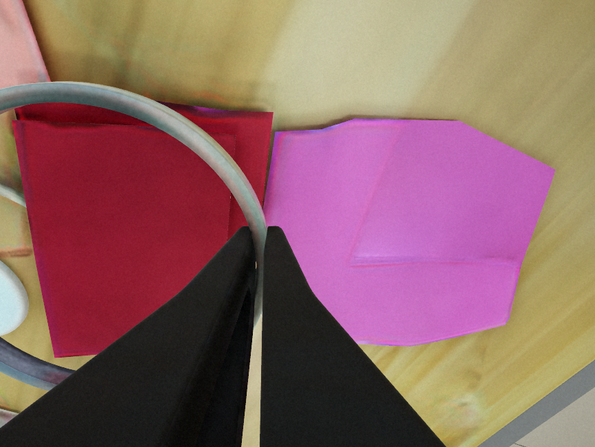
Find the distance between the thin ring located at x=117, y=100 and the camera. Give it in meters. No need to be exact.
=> 0.07 m
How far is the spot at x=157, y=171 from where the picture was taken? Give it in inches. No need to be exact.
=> 5 in
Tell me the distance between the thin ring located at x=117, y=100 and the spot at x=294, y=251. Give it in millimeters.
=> 107 mm
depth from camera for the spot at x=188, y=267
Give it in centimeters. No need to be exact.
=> 16 cm
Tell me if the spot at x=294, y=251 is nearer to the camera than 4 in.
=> No
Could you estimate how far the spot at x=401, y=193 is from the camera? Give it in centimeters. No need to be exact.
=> 15 cm
